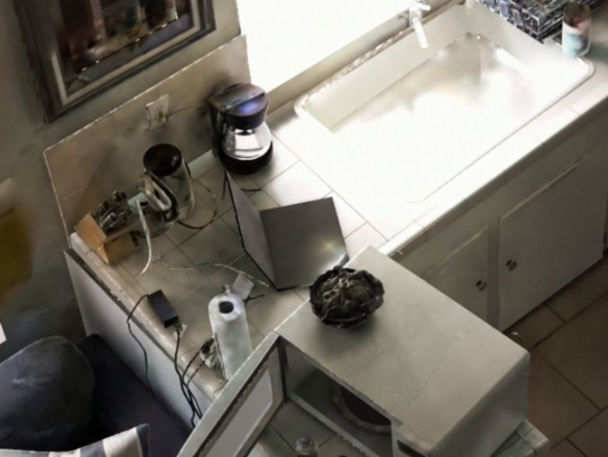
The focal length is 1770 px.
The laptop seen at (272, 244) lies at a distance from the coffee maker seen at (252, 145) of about 0.30 m.
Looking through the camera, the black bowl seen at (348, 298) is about 4.34 m away.
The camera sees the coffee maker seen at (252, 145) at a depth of 5.04 m.
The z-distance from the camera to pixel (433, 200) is 5.01 m.
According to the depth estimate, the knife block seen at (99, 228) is 4.81 m from the camera.
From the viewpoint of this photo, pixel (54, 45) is 4.50 m away.
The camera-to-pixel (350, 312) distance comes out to 4.33 m.
